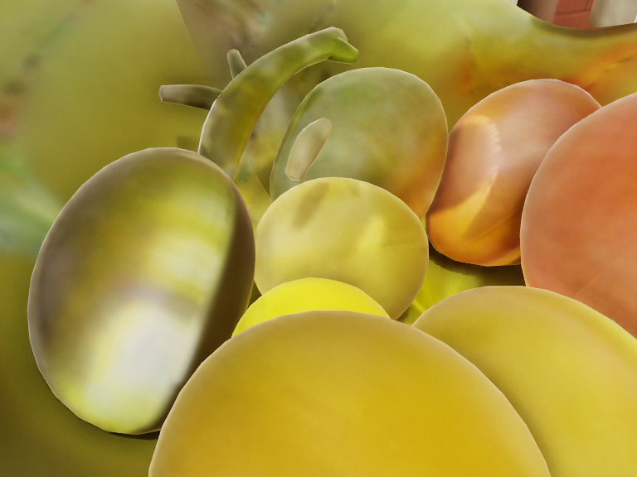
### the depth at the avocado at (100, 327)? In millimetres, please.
115 millimeters

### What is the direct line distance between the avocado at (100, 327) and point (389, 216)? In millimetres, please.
83 millimeters

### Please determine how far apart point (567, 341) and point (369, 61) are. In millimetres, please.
178 millimeters

